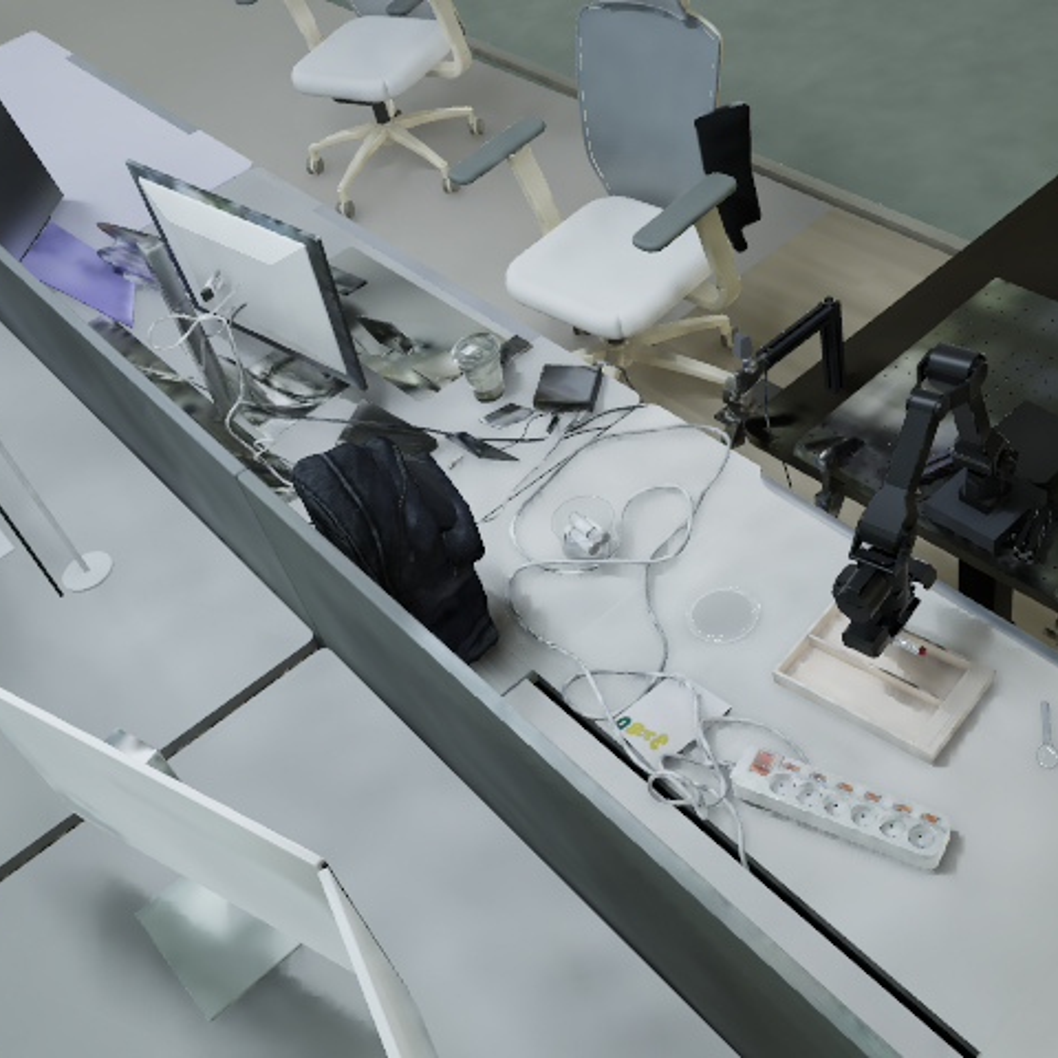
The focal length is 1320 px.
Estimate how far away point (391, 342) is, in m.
2.893
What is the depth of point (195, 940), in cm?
196.0
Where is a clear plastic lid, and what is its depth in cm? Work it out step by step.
Location: (704, 613)
Opposite edges: (685, 614), (758, 614)
Span in the image = 758 - 685 = 73 px
True span ≈ 12.3 cm
Depth = focal length * true span / span in the image = 1320 * 12.3 / 73 = 222.4 cm
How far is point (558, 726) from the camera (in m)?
2.117
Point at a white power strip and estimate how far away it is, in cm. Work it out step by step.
Location: (776, 783)
Opposite edges: (721, 761), (945, 845)
Span in the image = sqrt((945 - 721)^2 + (845 - 761)^2) = 239 px
True span ≈ 34.3 cm
Depth = focal length * true span / span in the image = 1320 * 34.3 / 239 = 189.4 cm
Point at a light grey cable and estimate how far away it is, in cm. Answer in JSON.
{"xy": [724, 785], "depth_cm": 194.3}
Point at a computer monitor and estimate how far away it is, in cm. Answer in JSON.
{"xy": [270, 250], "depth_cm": 250.9}
